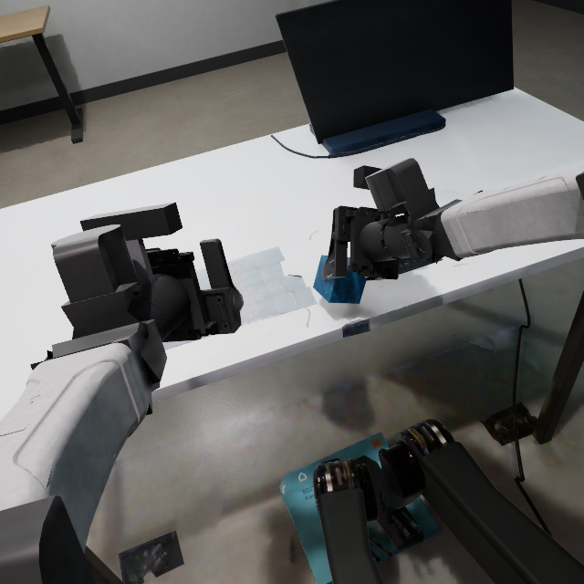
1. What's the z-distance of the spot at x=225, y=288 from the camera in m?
Roughly 0.52 metres
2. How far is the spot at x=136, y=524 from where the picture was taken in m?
Roughly 1.41 metres
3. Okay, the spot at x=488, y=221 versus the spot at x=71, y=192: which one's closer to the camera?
The spot at x=488, y=221
